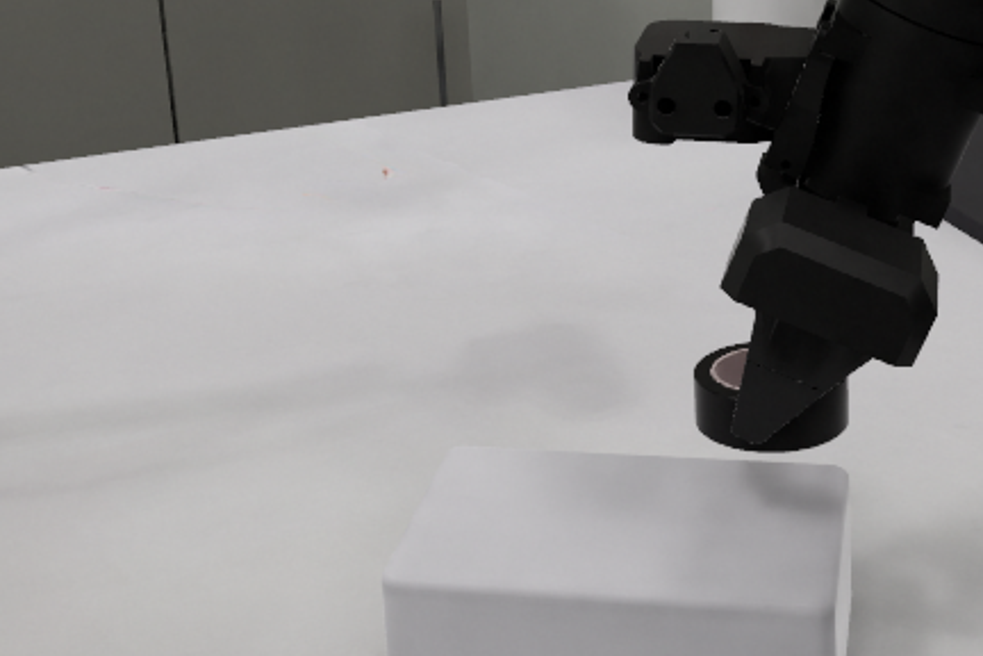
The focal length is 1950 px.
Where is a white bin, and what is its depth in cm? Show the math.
Pixel: (676, 545)
Opposite edges: (382, 584), (850, 608)
Size in the image = √((850 - 382)² + (608 - 584)²) = 469 px
True size ≈ 15.6 cm
Distance from the camera = focal length · true size / size in the image = 1950 · 15.6 / 469 = 64.9 cm
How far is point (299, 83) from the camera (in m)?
2.509
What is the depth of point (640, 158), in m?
1.257
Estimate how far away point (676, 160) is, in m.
1.247
